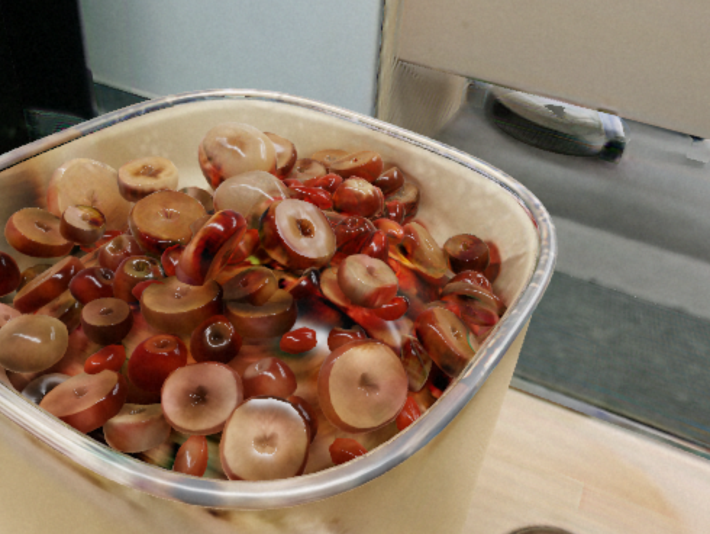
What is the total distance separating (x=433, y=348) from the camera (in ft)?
0.480

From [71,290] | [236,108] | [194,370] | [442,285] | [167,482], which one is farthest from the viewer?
[236,108]

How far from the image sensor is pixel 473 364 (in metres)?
0.144

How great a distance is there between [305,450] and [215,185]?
7.6 cm

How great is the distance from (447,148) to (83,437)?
13.7 centimetres

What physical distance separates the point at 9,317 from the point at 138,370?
43 millimetres

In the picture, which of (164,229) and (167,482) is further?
(164,229)

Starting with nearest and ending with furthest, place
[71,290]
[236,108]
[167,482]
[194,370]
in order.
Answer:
[167,482], [194,370], [71,290], [236,108]

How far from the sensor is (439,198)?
21.7cm

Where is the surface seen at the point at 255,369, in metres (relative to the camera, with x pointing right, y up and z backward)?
(-0.020, -0.021, -0.145)

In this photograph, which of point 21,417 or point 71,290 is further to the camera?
point 71,290

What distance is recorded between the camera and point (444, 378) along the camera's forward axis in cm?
16.0

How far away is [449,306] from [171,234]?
69mm

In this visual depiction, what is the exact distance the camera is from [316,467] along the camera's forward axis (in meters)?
0.140

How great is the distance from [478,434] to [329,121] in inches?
4.63

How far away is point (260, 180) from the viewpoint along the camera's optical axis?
170 millimetres

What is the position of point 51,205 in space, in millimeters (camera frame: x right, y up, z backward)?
(-83, 17, -193)

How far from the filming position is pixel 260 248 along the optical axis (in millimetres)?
170

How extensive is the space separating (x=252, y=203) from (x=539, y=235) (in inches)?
3.08

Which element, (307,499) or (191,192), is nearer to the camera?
(307,499)

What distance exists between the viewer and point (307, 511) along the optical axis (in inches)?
4.70

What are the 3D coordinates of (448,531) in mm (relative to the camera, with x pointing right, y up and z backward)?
(24, -68, -181)

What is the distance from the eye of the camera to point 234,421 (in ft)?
0.442
